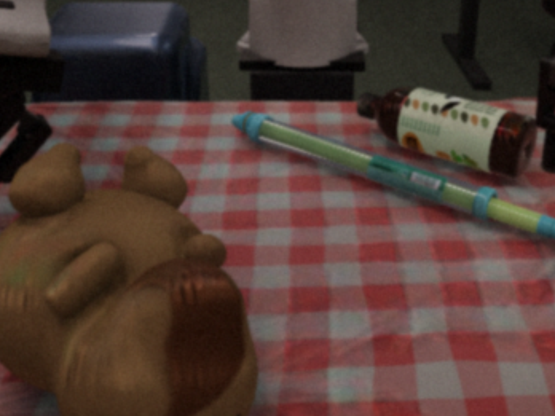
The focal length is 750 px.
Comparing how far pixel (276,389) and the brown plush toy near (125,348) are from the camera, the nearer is the brown plush toy near (125,348).
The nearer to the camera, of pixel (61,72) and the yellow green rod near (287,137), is pixel (61,72).
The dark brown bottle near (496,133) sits 71 cm from the camera.
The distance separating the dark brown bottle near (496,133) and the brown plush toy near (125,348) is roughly 44 cm.
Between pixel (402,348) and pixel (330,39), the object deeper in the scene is pixel (330,39).
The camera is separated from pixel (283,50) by 99 cm.
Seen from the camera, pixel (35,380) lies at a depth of 46 cm.
